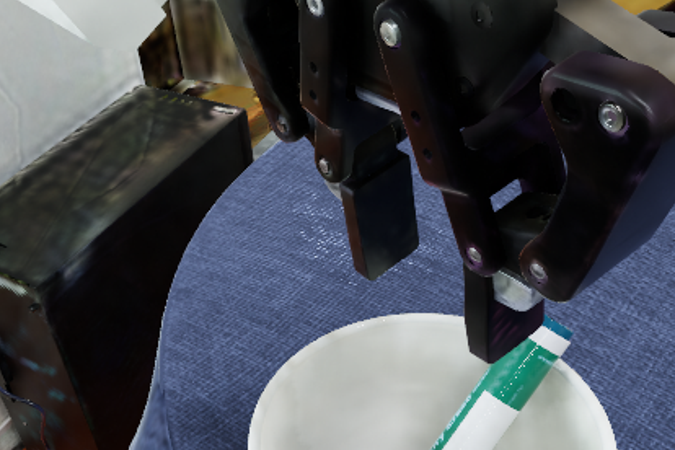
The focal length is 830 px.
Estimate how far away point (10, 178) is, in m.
1.164
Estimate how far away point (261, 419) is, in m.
0.294
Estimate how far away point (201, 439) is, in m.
0.407
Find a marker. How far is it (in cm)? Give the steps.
Position in the image: (483, 421)
Endpoints: (453, 415), (495, 446)
Apparent span = sqrt((495 - 453)^2 + (446 - 415)^2) = 52 px
Real span ≈ 1.7 cm
Distance = focal length * real span / apparent span = 830 * 1.7 / 52 = 27.1 cm
